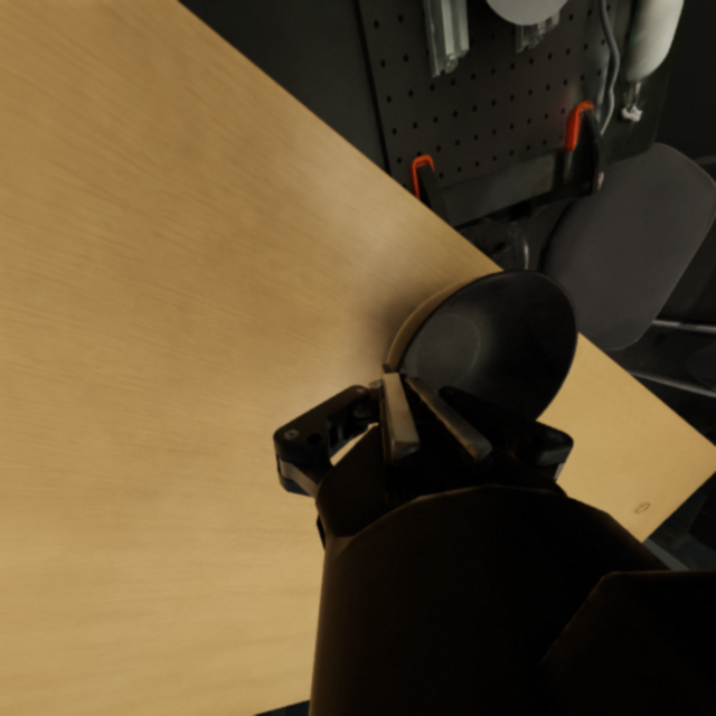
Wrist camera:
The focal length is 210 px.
farther-by the white gadget at (644, 41) vs the surface at (272, 352): 6.5 cm.
the surface at (450, 102) camera range: 23.0 cm.
the surface at (247, 380) distance from lens: 18.8 cm.
farther item, the surface at (329, 128) vs the surface at (77, 437): The surface at (77, 437).
